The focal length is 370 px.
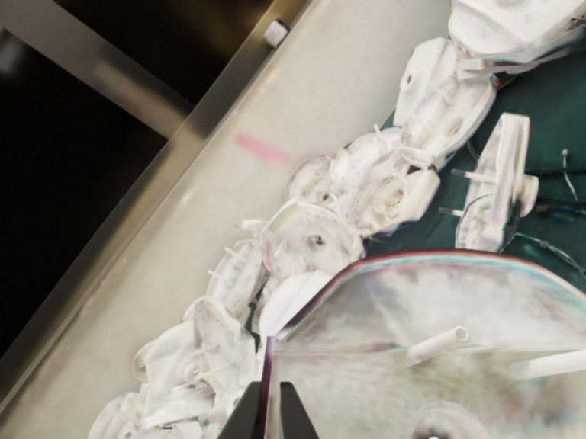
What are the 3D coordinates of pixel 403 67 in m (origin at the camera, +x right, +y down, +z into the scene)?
(0.169, -0.234, 0.570)

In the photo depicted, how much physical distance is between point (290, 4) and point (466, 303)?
23.48 inches

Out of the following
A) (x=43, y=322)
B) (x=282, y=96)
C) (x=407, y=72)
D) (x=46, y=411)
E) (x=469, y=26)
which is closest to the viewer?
(x=469, y=26)

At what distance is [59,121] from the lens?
571 millimetres

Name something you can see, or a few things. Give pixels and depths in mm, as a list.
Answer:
- small whitish box [273, 43]: 548 mm
- white housing [499, 196]: 235 mm

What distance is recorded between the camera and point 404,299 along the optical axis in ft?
0.374

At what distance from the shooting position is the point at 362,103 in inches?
22.47

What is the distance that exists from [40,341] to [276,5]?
0.687m

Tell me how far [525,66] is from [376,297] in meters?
0.347

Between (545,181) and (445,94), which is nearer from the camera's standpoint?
(545,181)

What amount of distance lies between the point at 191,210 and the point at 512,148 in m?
0.429

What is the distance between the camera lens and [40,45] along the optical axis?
1.700 feet

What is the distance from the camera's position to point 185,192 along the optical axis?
1.780 ft

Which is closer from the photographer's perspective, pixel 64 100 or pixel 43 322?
pixel 64 100

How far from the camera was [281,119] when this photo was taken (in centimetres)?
54.6

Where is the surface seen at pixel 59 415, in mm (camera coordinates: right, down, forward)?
(-377, 317, 599)

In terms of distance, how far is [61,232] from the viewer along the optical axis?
621 millimetres

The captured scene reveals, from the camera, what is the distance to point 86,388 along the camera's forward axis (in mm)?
597
